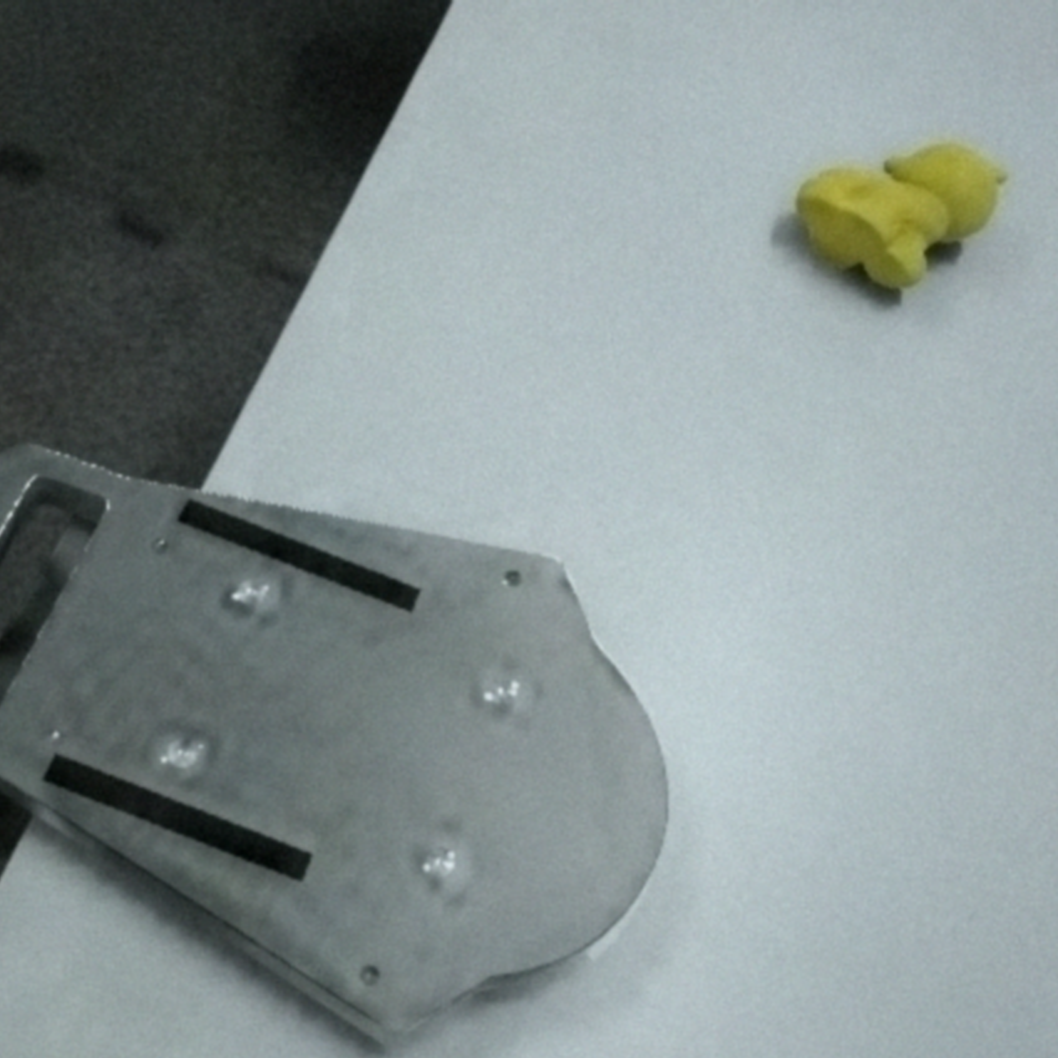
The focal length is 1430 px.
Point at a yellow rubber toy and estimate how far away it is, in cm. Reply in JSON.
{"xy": [835, 207], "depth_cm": 63.4}
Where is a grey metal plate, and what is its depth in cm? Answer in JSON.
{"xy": [189, 649], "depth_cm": 51.5}
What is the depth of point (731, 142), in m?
0.69
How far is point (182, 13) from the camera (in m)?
1.58
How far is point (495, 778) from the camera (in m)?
0.51
